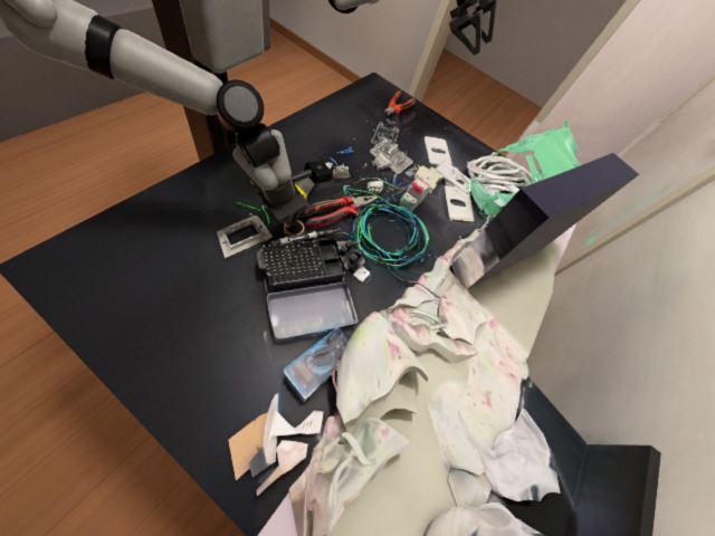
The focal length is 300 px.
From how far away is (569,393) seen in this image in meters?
0.75

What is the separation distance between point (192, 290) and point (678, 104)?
2.17 m

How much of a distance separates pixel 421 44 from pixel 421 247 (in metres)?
1.91

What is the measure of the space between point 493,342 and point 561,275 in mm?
869

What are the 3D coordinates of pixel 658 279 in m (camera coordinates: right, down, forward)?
(0.754, 0.029, 0.758)

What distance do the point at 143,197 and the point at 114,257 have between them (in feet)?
0.49

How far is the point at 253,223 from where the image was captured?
0.66m

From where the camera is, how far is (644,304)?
743 millimetres

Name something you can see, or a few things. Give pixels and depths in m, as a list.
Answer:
- circuit breaker [415,198]: 0.752 m
- black bit holder [293,262]: 0.592 m
- dark box [535,210]: 0.487 m
- white scrap [280,428]: 0.484 m
- green plastic bag [547,153]: 0.733 m
- black modules [349,259]: 0.644 m

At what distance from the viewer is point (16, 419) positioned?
3.372 ft

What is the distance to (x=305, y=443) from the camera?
475mm

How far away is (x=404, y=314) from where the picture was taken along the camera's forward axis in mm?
603

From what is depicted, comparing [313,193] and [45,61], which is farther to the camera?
[45,61]

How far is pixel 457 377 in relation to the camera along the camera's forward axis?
58.1cm

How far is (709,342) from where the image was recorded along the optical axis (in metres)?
0.54

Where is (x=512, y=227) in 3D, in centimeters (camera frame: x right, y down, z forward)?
(27.2, -7.2, 53.3)

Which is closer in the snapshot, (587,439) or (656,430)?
(656,430)

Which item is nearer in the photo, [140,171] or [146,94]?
[140,171]
